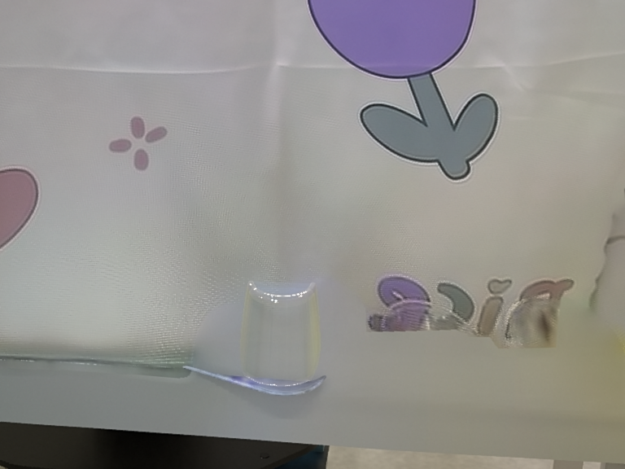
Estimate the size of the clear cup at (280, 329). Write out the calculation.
Actual size: about 9.5 cm
Edge pixels: (279, 385), (281, 282)
Size in the image = sqrt((281 - 279)^2 + (385 - 282)^2) = 103 px
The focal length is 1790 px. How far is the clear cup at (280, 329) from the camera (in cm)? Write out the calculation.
Distance = focal length * actual size / size in the image = 1790 * 9.5 / 103 = 165.1 cm
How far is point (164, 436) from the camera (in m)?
2.387
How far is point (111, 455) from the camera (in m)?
2.345
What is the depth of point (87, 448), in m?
2.357
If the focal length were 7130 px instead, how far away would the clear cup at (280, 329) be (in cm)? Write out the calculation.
Distance = focal length * actual size / size in the image = 7130 * 9.5 / 103 = 657.6 cm
